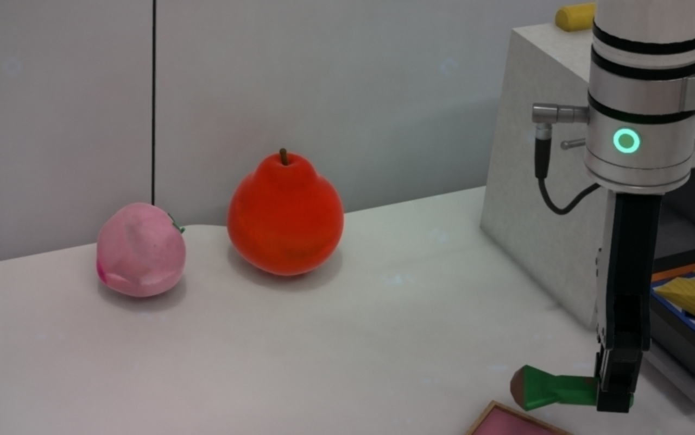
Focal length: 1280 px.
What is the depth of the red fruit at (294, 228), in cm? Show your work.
Real span ≈ 8.5 cm
Endpoints: (244, 177), (325, 260)
Span in the image = √((325 - 244)² + (260 - 177)²) = 116 px
Depth = focal length × real span / span in the image = 1280 × 8.5 / 116 = 93.8 cm
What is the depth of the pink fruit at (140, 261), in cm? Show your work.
Real span ≈ 6.5 cm
Endpoints: (139, 296), (142, 202)
Span in the image = √((142 - 139)² + (296 - 202)²) = 94 px
Depth = focal length × real span / span in the image = 1280 × 6.5 / 94 = 88.5 cm
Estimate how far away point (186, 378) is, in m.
0.835
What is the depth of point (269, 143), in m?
0.997
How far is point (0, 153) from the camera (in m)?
0.893
